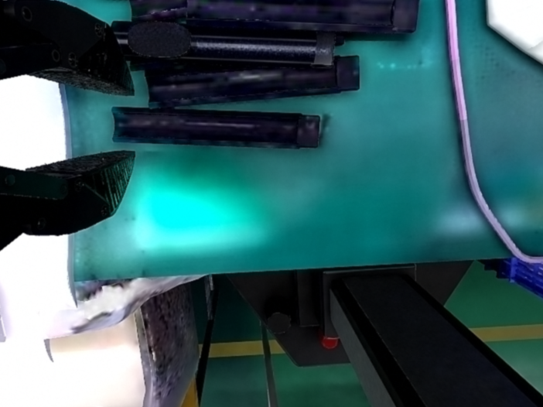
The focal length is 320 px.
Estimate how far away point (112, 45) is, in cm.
15.1
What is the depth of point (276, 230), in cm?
22.0
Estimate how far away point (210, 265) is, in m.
0.23
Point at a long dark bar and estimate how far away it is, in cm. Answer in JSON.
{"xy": [186, 89], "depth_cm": 20.0}
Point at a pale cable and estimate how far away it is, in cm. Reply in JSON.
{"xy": [512, 246], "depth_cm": 21.4}
